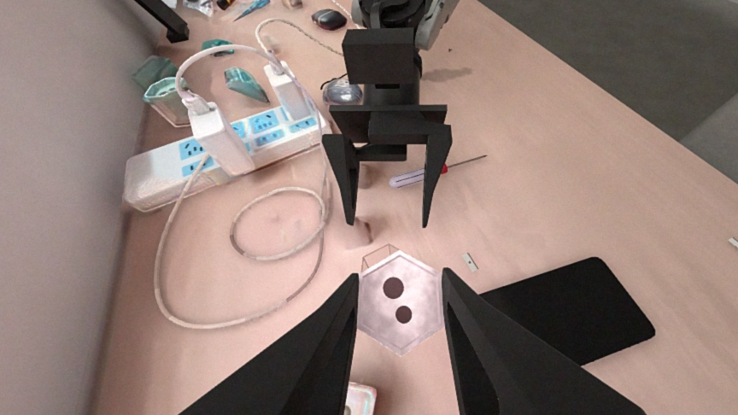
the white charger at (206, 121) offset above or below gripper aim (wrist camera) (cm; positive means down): -4.7
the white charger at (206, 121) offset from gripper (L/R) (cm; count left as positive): 18.5
